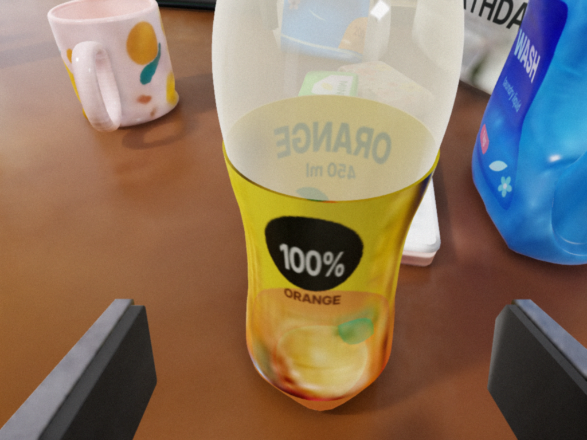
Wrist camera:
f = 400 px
sideways offset the clear juice bottle located at (341,180) vs gripper
[cm] Format: JSON Use signs: + is right.
Answer: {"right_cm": 0.5}
sideways offset pixel (558,110) vs gripper
[cm] Format: JSON Count right as positive.
Answer: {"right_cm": 14.0}
What's the lateral misalignment of the pink mug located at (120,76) relative to the jaws? [cm] Format: JSON Positive means right.
Answer: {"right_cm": -16.1}
Which way to pixel (504,82) from the tool tip, left or right? Format: JSON
Answer: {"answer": "right"}
